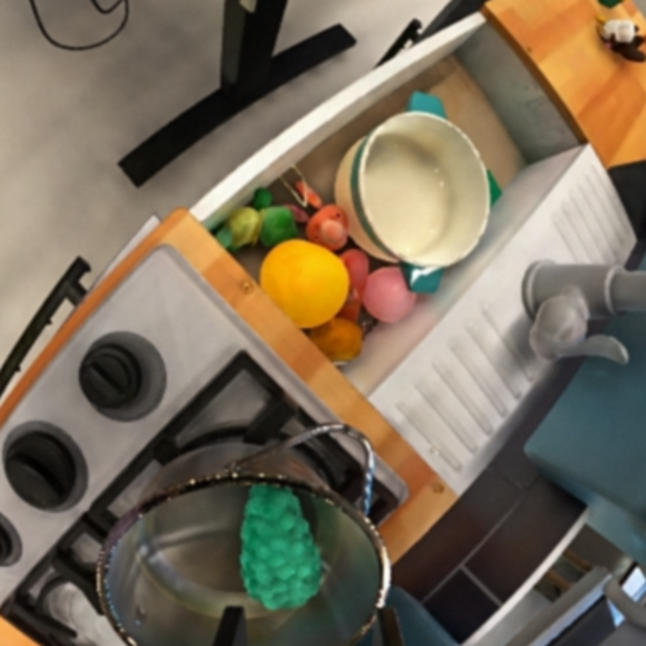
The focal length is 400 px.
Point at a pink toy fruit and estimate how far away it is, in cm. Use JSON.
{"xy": [392, 301], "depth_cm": 30.0}
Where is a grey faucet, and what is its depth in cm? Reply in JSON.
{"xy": [624, 293], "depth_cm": 19.0}
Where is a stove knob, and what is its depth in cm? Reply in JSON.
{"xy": [110, 384], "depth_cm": 17.8}
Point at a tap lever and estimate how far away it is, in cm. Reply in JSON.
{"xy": [611, 349], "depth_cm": 17.6}
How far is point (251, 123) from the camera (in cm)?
75.1
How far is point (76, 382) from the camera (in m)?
0.193
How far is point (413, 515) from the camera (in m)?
0.266
